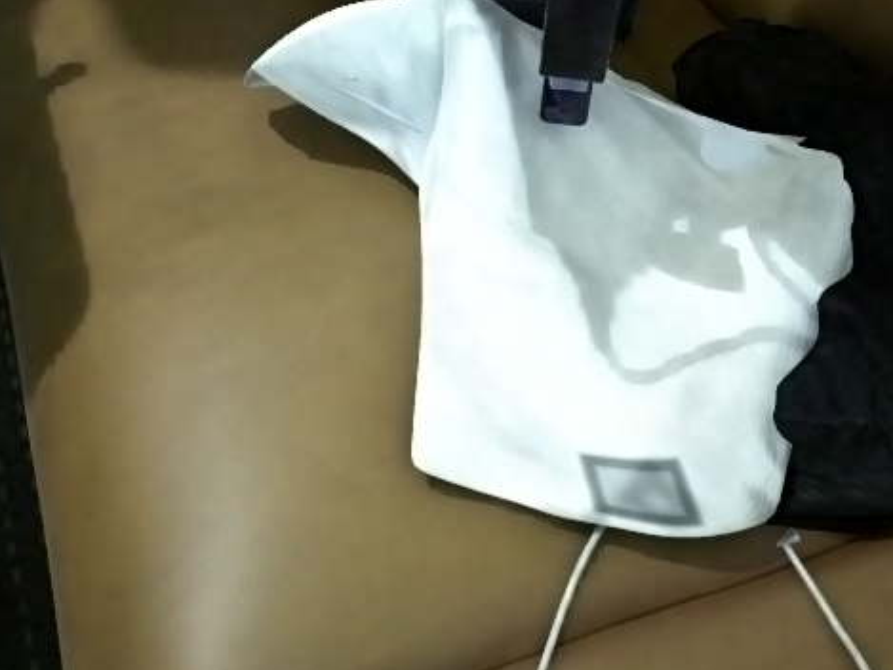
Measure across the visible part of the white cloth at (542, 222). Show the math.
True span ~ 21.5 cm
Edges: (426, 473), (612, 72)
Span in the image = sqrt((612 - 426)**2 + (473 - 72)**2) = 442 px
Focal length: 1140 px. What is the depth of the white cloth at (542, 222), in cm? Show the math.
Distance = focal length * true span / span in the image = 1140 * 21.5 / 442 = 55.5 cm
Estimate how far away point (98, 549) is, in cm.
50.3
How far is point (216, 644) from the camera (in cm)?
46.5
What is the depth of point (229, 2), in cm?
74.4
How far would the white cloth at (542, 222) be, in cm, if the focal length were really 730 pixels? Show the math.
Distance = focal length * true span / span in the image = 730 * 21.5 / 442 = 35.5 cm
